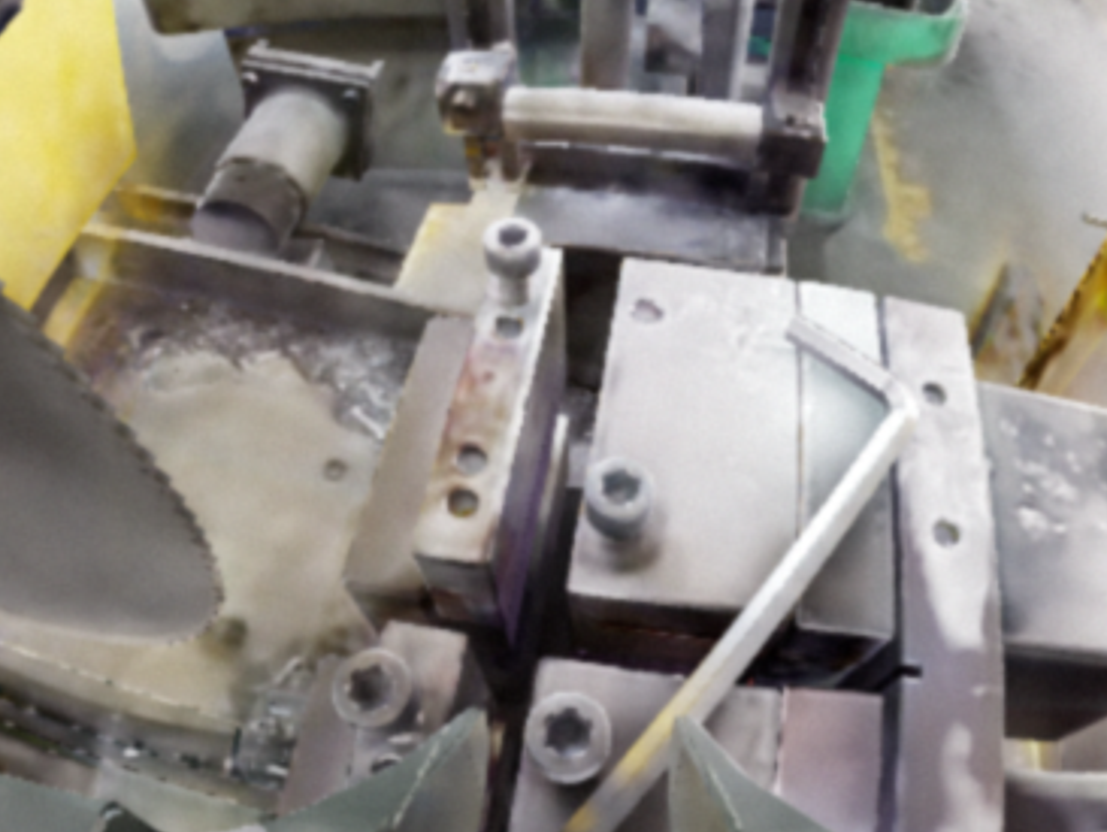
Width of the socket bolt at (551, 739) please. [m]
0.015 meters
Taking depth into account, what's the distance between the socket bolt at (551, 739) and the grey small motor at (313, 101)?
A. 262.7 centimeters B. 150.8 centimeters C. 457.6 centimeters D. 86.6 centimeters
D
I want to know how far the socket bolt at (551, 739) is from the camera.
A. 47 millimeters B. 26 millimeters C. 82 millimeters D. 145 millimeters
D
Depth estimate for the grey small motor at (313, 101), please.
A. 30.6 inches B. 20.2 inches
A
